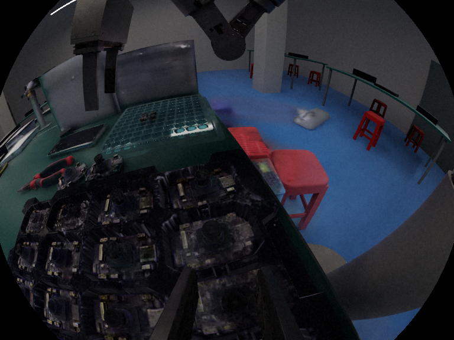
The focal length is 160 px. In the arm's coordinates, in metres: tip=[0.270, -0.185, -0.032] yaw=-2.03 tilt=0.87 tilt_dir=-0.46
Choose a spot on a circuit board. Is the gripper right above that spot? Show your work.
Circuit board: at (188, 251)
Spot straight below the gripper: (227, 288)
Offset right in the image ~ -0.029 m
Offset up in the image ~ 0.028 m
Image right, in the arm's axes = (cos(yaw), sin(yaw)) = (cos(-2.03), sin(-2.03)) = (-0.443, -0.896)
Image up, in the arm's axes = (-sin(yaw), cos(yaw)) = (0.896, -0.443)
Move = offset right * image right + offset up * image up = -0.029 * (-0.443, -0.896) + 0.028 * (0.896, -0.443) = (0.038, 0.014) m
Goal = tip + move = (0.270, -0.185) + (0.038, 0.014) = (0.308, -0.171) m
Length of the move = sqrt(0.038**2 + 0.014**2) = 0.040 m
Lined up (within 0.02 m)? 0.040 >= 0.02, so no
